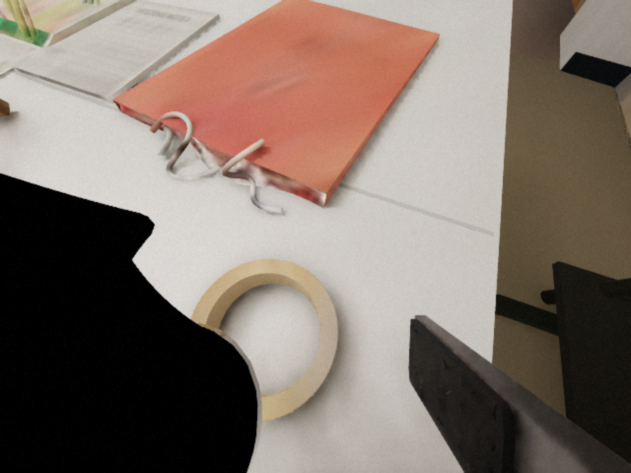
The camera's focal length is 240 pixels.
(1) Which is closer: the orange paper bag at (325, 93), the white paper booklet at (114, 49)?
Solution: the orange paper bag
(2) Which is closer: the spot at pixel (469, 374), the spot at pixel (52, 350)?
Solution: the spot at pixel (52, 350)
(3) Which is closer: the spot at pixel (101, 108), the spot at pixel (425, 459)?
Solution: the spot at pixel (425, 459)
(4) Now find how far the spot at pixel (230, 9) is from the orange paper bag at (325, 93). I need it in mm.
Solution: roughly 327 mm
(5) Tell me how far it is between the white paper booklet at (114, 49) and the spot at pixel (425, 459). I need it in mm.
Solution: roughly 591 mm
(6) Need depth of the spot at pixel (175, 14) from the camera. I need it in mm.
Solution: roughly 418 mm
